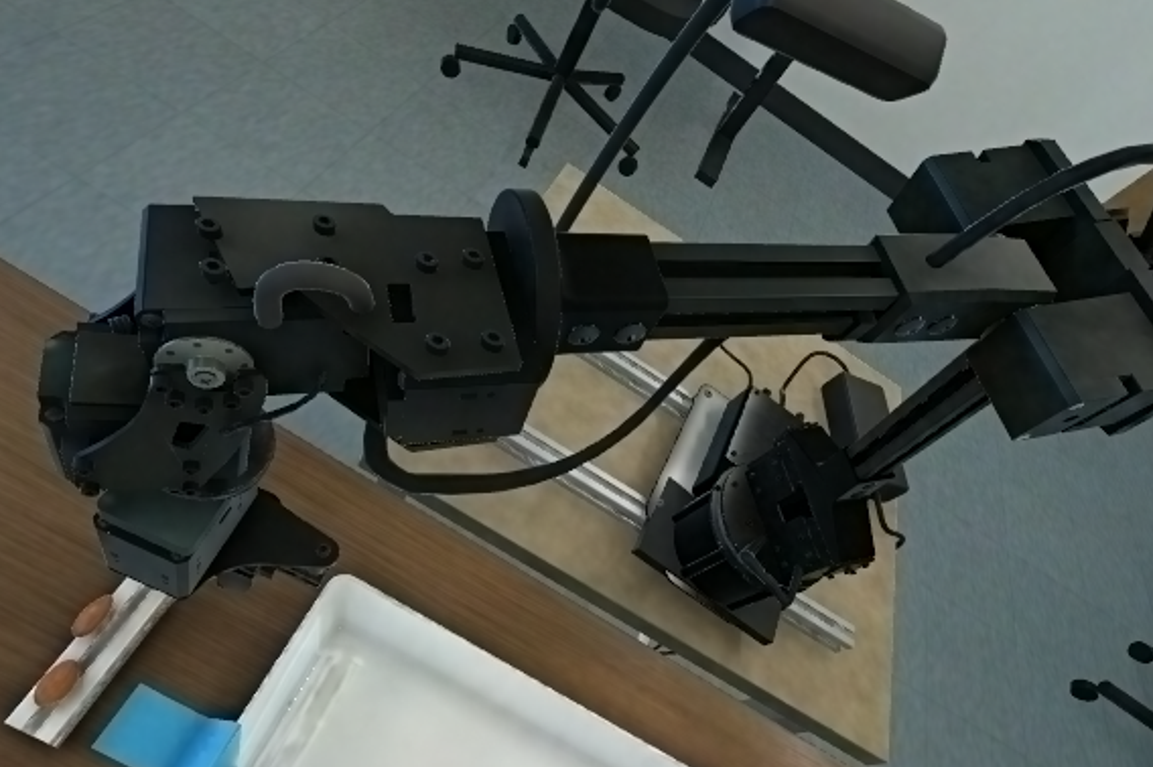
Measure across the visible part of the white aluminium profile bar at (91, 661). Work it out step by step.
Physical size ≈ 2.2 cm
Edge pixels: (71, 645), (111, 677)
Apparent size = sqrt((111 - 71)^2 + (677 - 645)^2) = 51 px
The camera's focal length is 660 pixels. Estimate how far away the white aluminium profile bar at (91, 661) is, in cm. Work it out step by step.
Distance from the camera = focal length * physical size / apparent size = 660 * 2.2 / 51 = 28.5 cm
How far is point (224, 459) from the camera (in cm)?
17.5
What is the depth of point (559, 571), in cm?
51.9
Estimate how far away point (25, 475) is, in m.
0.329
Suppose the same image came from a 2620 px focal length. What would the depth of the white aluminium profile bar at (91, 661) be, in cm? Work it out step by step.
Distance from the camera = focal length * physical size / apparent size = 2620 * 2.2 / 51 = 113.0 cm
